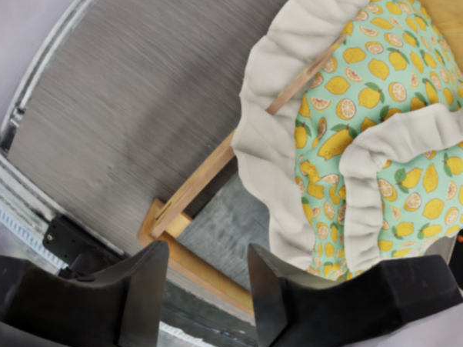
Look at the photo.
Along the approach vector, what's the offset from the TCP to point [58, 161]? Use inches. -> Around 7.0 inches forward.
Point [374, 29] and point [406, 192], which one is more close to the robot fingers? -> The nearer one: point [406, 192].
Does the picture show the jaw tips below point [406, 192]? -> Yes.
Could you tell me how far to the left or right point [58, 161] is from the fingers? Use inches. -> 9.3 inches left, more or less.
